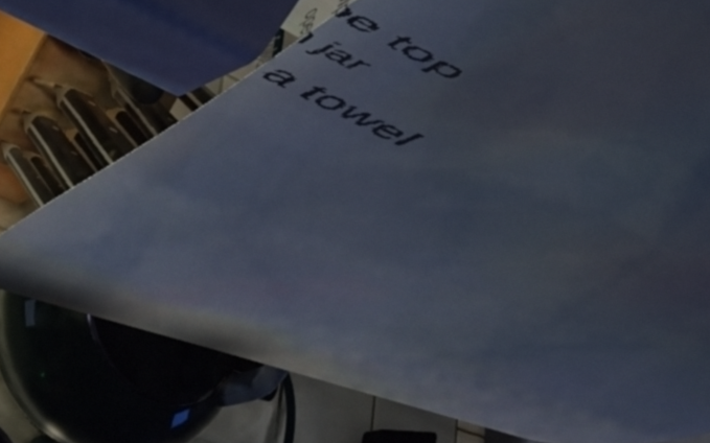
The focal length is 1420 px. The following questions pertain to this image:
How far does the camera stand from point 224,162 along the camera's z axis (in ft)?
2.182

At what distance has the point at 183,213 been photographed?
710 mm

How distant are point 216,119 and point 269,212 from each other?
8.7cm

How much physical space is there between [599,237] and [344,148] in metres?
0.152

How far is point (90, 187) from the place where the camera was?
688 mm

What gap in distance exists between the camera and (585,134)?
0.643m

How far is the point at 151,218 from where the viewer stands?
0.715 metres

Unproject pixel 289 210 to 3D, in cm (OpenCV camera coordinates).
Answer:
(-3.3, -0.5, 70.6)

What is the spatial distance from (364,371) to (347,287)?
0.143m

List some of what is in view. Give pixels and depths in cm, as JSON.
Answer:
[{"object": "kitchen knife", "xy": [78, 100], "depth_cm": 87.7}]

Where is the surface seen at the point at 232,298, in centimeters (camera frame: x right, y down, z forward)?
(-6.9, 4.4, 80.3)

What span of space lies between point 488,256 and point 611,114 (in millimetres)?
142

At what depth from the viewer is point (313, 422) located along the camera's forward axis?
1236mm

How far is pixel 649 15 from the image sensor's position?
0.569m

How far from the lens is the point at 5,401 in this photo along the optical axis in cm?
102.7
